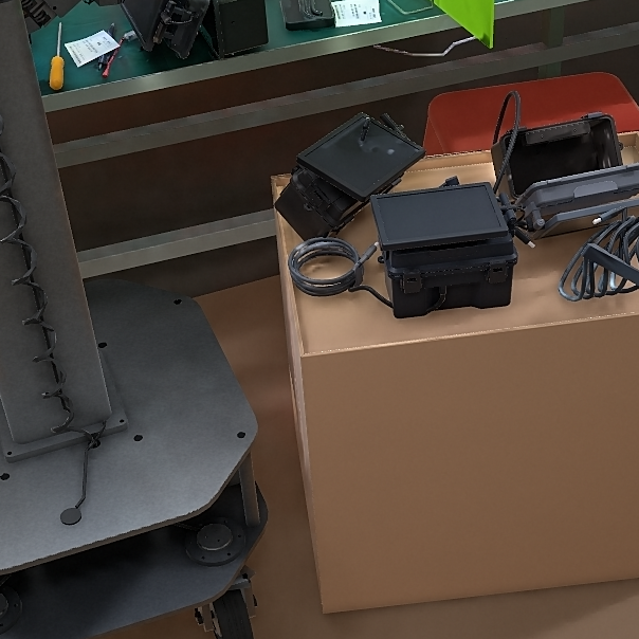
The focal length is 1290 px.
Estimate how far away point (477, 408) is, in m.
1.772
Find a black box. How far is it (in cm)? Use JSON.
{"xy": [336, 187], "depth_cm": 181.2}
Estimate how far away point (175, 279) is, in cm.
274.3
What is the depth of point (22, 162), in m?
1.512
